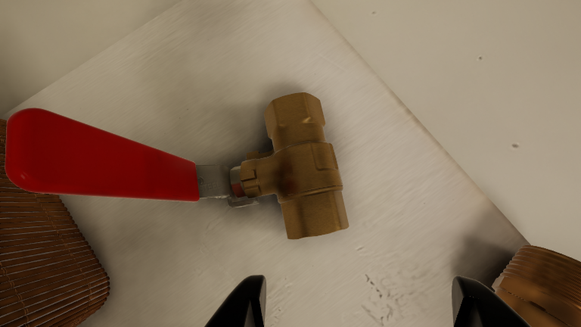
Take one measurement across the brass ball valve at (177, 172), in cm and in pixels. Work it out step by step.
Real size ≈ 9.1 cm
Edge pixels: (11, 182), (337, 163)
Size in pixels = √((337 - 11)² + (182 - 163)²) = 327 px
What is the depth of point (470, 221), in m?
0.127
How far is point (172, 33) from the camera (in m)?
0.146
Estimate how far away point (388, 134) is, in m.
0.134
